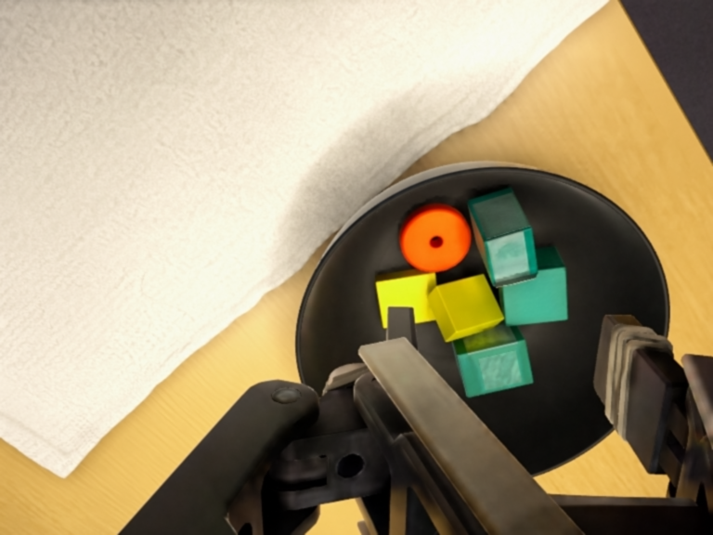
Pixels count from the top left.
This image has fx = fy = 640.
please estimate depth for the thick yellow block at x=470, y=298
Report lengths in cm. A rough figure will do. Leave out the unit. -> 33
please estimate depth for the teal-green block at x=496, y=240
Report lengths in cm. A rough figure will do. Leave out the unit. -> 29
please estimate depth for the orange ring block at x=417, y=223
Report lengths in cm. A rough figure will do. Leave out the unit. -> 32
please estimate depth for the surface at x=684, y=445
Report lengths in cm. A rough figure will do. Leave out the unit. -> 12
please estimate depth for the surface at x=501, y=351
Report lengths in cm. A rough figure will do. Leave out the unit. -> 32
please estimate depth for the surface at x=611, y=266
Report lengths in cm. A rough figure will do. Leave out the unit. -> 32
